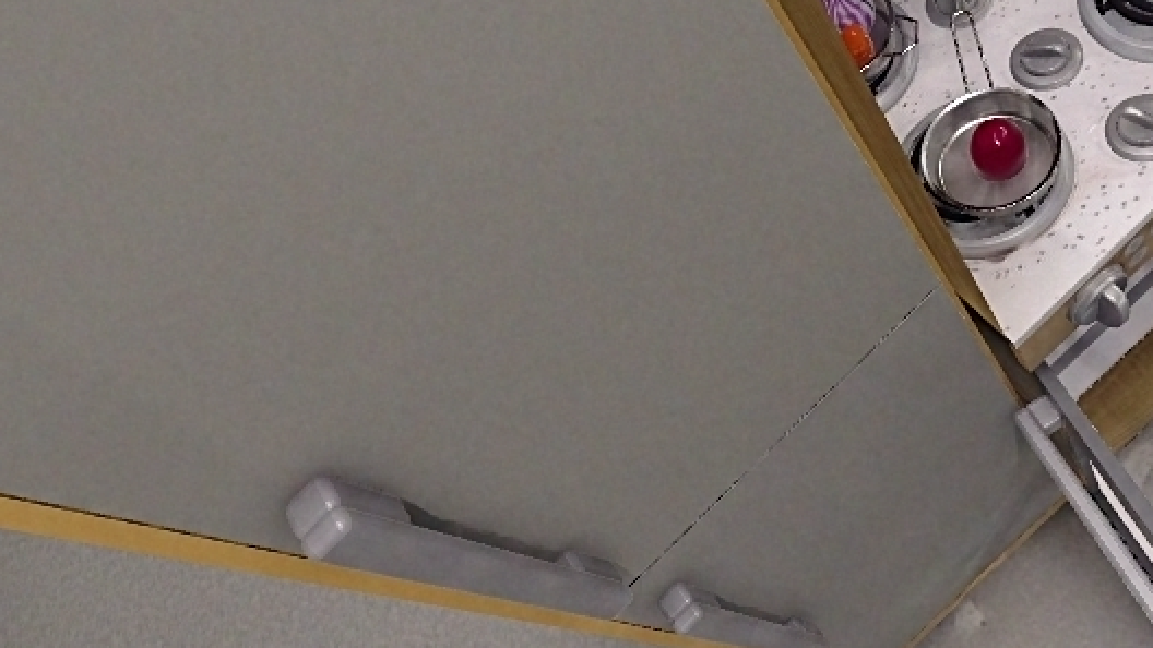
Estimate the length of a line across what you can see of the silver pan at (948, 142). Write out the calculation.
Actual span ≈ 8.5 cm
Edge pixels: (945, 108), (1061, 134)
Apparent span = √((1061 − 945)² + (134 − 108)²) = 119 px
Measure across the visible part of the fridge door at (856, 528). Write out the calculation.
Actual span ≈ 28.1 cm
Edge pixels: (736, 646), (1005, 384)
Apparent span = √((1005 − 736)² + (646 − 384)²) = 376 px
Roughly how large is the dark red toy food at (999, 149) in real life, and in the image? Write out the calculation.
Actual span ≈ 4.7 cm
Edge pixels: (999, 117), (999, 181)
Apparent span = 181 − 117 = 64 px
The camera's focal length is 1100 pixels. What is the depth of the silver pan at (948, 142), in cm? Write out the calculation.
Depth = focal length × actual span ÷ apparent span = 1100 × 8.5 ÷ 119 = 78.6 cm
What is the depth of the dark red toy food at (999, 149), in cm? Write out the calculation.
Depth = focal length × actual span ÷ apparent span = 1100 × 4.7 ÷ 64 = 80.8 cm
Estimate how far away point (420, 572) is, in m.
0.457
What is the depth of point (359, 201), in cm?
35.2
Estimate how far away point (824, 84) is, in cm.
48.0
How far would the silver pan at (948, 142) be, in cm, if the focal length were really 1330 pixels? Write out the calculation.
Depth = focal length × actual span ÷ apparent span = 1330 × 8.5 ÷ 119 = 95.0 cm
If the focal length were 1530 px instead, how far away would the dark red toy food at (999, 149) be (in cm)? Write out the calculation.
Depth = focal length × actual span ÷ apparent span = 1530 × 4.7 ÷ 64 = 112.4 cm
